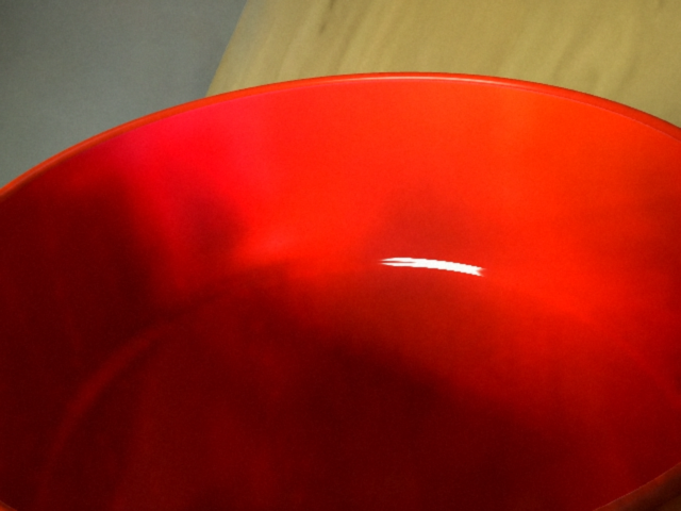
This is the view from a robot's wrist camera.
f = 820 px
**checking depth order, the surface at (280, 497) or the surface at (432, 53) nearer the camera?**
surface at (280, 497)

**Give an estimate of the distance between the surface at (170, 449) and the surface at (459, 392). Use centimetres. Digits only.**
4.6

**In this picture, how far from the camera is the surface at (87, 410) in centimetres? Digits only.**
10.5

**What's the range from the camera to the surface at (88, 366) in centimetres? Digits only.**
10.6

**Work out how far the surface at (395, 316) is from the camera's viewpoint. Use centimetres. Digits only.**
12.9

